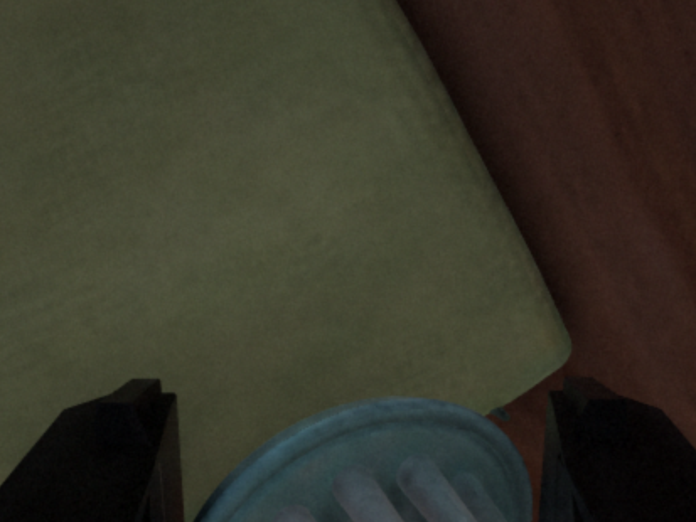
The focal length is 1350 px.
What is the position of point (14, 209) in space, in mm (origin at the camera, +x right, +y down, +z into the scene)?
(-43, -7, 173)

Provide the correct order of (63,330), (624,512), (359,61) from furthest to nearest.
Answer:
(63,330), (359,61), (624,512)

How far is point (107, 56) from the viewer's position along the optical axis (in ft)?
0.53

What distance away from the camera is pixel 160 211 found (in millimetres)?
175

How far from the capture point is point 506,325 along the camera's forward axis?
0.19m

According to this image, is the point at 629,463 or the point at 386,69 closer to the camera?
the point at 629,463

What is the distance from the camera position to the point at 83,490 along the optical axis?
119mm

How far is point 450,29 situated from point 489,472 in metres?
0.06

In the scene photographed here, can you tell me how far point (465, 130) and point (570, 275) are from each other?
0.111 ft

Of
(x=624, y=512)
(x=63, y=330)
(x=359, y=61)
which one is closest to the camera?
(x=624, y=512)

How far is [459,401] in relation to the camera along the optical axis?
0.652 feet

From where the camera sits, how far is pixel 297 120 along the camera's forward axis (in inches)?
6.60

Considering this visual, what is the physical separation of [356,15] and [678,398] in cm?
9.0

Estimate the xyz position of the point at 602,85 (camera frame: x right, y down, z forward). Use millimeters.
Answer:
(33, -23, 177)

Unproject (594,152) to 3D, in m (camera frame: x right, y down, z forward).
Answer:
(0.034, -0.015, 0.183)

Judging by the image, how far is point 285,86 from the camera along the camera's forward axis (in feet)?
0.54

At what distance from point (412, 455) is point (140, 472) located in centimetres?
2.7

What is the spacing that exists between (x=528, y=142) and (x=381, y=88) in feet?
0.09

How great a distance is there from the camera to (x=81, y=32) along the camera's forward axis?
158 millimetres

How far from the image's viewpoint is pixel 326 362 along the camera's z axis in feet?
0.63

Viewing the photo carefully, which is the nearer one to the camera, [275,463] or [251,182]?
[275,463]

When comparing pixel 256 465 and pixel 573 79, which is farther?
pixel 573 79

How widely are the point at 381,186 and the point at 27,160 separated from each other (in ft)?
0.15
